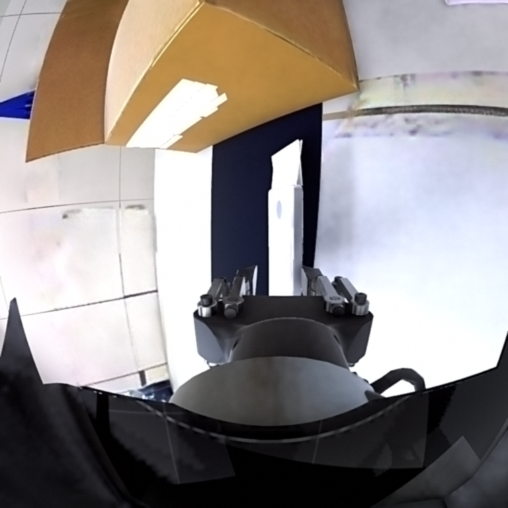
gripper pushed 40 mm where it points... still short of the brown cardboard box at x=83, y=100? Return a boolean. true
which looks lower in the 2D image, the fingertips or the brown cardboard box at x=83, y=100 the fingertips
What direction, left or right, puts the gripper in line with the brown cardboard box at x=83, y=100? left
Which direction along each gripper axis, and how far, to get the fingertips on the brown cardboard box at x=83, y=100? 291 mm left / 229 mm up / 95 mm forward
